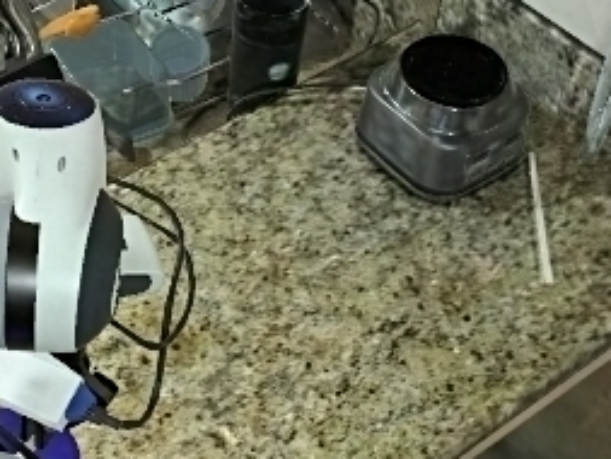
- Between the spot at column 170, row 158 and the dark container at column 428, row 124, what's the distance? Give it in feet. Digits only.
= 1.0
- Taking 3 feet as the threshold, is the dark container at column 428, row 124 beyond it from the camera? Answer yes or no.
= yes
- 10 feet: is the spot at column 141, row 206 farther than that from the camera? Answer yes or no.
= no
